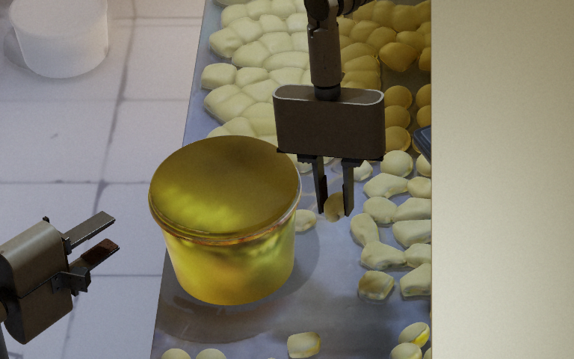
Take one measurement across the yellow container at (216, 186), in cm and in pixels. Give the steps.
True span ≈ 21.0 cm
Edges: (150, 186), (297, 186)
Span in pixels = 297 - 150 = 147 px
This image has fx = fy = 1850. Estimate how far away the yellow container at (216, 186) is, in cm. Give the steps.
Depth = focal length · true span / span in pixels = 1850 · 21.0 / 147 = 264.3 cm
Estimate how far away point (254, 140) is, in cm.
269.3
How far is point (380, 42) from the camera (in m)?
3.074
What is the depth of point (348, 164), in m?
2.491
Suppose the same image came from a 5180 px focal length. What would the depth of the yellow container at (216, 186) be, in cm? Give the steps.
Depth = focal length · true span / span in pixels = 5180 · 21.0 / 147 = 740.0 cm
